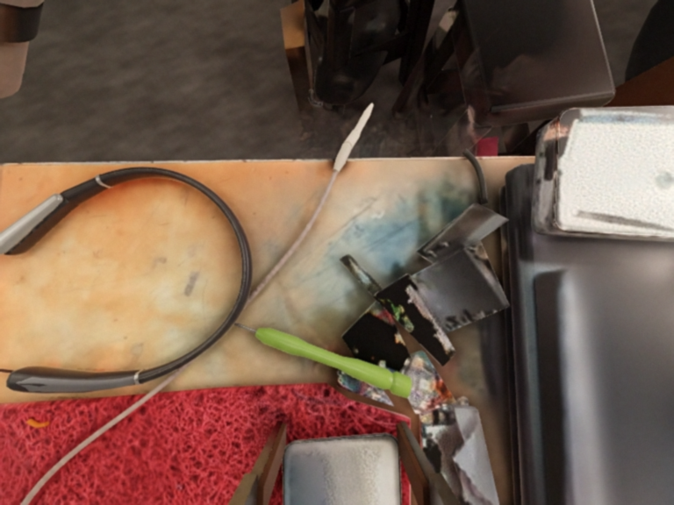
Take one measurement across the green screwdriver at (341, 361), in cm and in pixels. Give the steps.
Actual size ≈ 11.1 cm
Opposite edges: (258, 329), (410, 388)
Size in the image = √((410 - 258)² + (388 - 329)²) = 163 px
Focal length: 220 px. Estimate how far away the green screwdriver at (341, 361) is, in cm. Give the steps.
Distance = focal length · actual size / size in the image = 220 · 11.1 / 163 = 15.0 cm
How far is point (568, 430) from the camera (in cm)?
13.1
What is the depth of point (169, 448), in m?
0.149
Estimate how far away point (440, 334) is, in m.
0.151
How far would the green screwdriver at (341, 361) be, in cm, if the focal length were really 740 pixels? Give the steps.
Distance = focal length · actual size / size in the image = 740 · 11.1 / 163 = 50.4 cm
